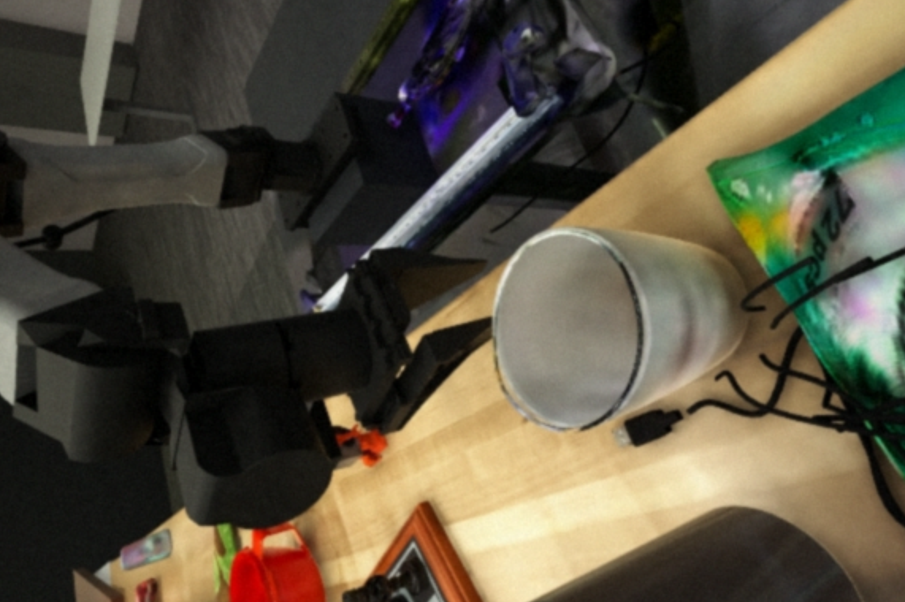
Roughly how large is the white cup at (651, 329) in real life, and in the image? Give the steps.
Real size ≈ 13.5 cm
Opposite edges: (493, 329), (746, 329)
Size in pixels = 746 − 493 = 253 px
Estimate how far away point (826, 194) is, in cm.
26.9
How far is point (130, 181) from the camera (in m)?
0.537
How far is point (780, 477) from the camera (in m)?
0.316
